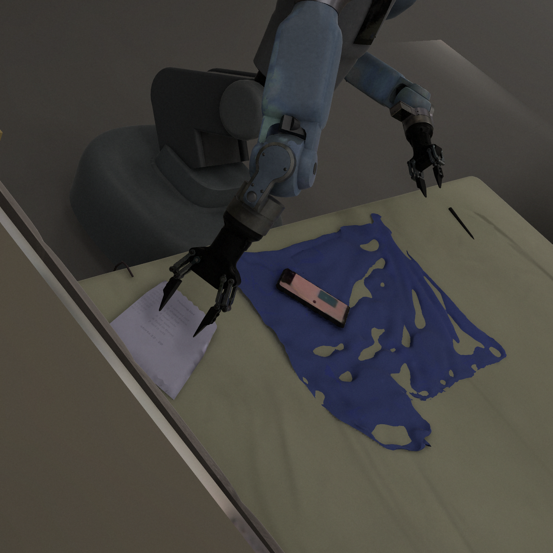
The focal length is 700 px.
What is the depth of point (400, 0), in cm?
171.3
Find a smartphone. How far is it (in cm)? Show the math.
Pixel: (325, 309)
Opposite edges: (279, 276), (346, 318)
Apparent size = √((346 - 279)² + (318 - 276)²) = 79 px
Real size ≈ 16.3 cm
Depth = focal length · real size / apparent size = 700 · 16.3 / 79 = 144.4 cm
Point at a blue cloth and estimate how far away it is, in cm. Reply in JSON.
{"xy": [364, 411], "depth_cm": 129.3}
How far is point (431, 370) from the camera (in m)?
1.50
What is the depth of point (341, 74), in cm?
168.4
